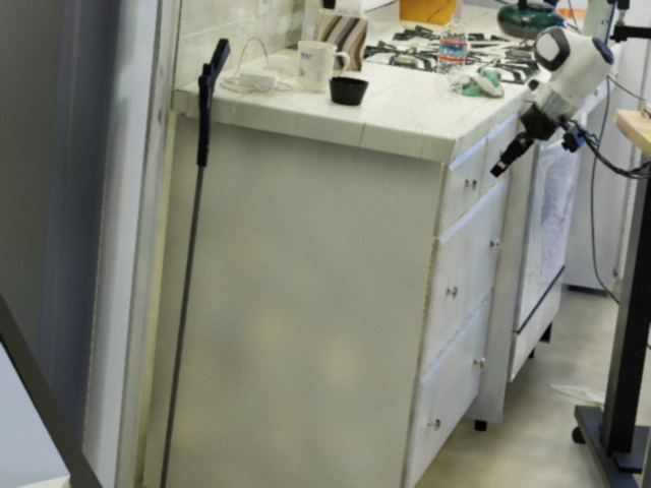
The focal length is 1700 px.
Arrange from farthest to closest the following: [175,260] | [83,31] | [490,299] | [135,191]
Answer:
[490,299]
[175,260]
[135,191]
[83,31]

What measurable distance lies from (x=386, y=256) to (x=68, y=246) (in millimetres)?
1193

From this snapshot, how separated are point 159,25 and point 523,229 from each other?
1229 mm

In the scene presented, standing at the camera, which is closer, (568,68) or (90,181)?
(90,181)

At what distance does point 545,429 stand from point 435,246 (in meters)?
1.150

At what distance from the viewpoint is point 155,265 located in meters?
3.730

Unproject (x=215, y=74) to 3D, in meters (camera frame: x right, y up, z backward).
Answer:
(-0.227, 0.349, -3.508)

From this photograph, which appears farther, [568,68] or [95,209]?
[568,68]

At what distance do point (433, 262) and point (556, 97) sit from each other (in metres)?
0.430

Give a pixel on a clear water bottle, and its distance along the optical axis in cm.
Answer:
(453, 58), 382.0 cm

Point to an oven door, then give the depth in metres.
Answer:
[541, 198], 4.372 metres

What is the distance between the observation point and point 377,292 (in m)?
3.588

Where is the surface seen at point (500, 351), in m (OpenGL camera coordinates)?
(0.448, -0.274, -4.348)

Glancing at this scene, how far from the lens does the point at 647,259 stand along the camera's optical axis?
3983 mm

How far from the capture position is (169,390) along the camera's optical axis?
378.7cm

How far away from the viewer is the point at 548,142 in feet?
14.239

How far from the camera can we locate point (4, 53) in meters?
2.463

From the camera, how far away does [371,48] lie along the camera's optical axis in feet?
14.584

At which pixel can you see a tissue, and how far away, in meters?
(579, 392), 4.792 meters

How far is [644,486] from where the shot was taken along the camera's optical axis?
231.3 cm
